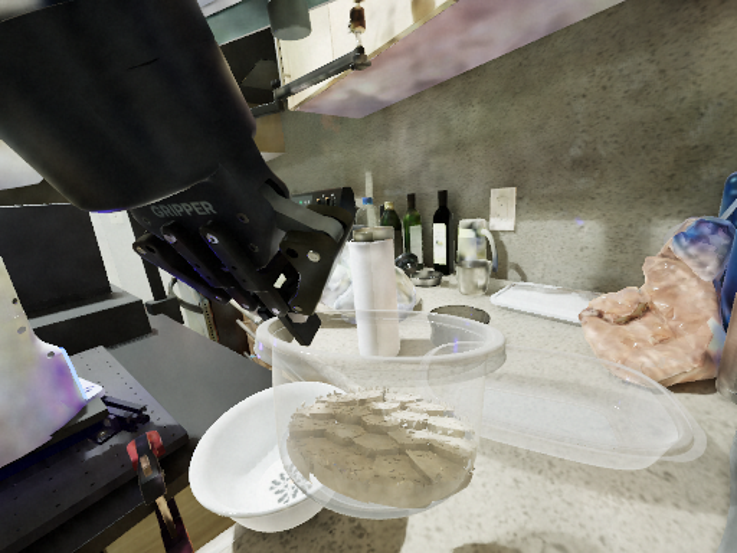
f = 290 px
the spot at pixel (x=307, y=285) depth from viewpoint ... 13.3 cm
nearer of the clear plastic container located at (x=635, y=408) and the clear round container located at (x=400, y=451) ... the clear round container
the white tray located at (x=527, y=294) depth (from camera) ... 67.0 cm
